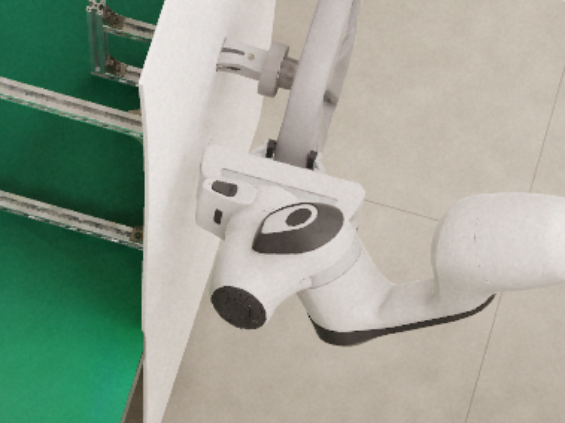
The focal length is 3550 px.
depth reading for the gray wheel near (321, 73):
4.3 m
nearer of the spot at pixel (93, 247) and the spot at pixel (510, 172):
the spot at pixel (93, 247)
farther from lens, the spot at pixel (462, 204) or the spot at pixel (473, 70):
the spot at pixel (473, 70)
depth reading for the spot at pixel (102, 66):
4.5 m
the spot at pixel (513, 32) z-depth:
5.5 m
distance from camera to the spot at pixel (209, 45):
4.2 m
